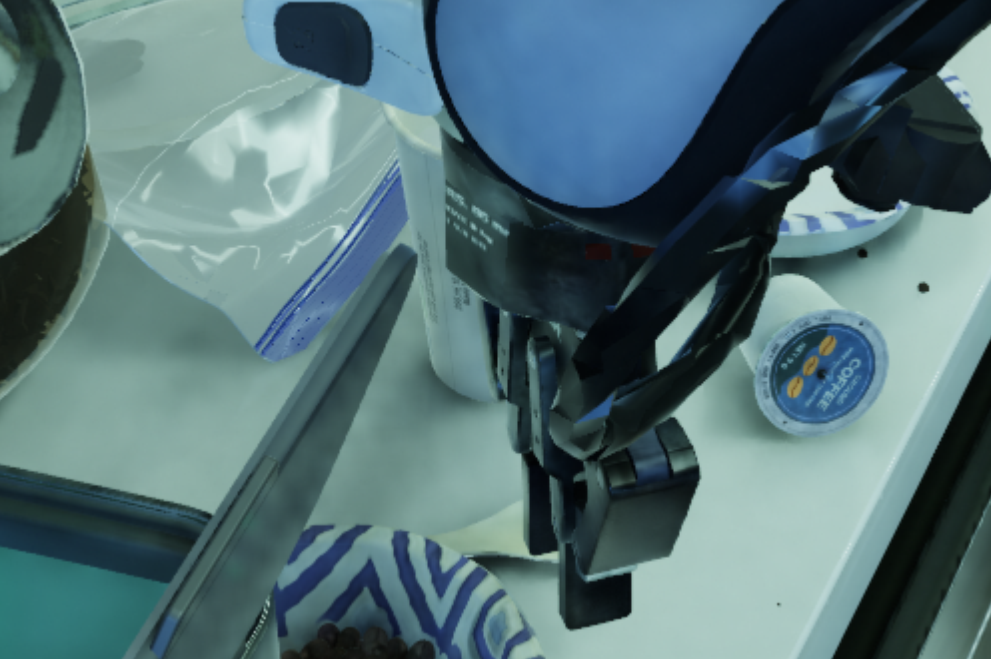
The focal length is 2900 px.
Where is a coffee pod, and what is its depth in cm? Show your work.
Pixel: (834, 370)
Edge pixels: (769, 420), (844, 307)
Apparent size = sqrt((844 - 769)**2 + (420 - 307)**2) = 136 px
Actual size ~ 4.9 cm
Depth = focal length * actual size / apparent size = 2900 * 4.9 / 136 = 104.5 cm
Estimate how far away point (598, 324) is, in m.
0.58
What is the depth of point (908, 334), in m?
1.09
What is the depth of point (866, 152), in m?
0.76
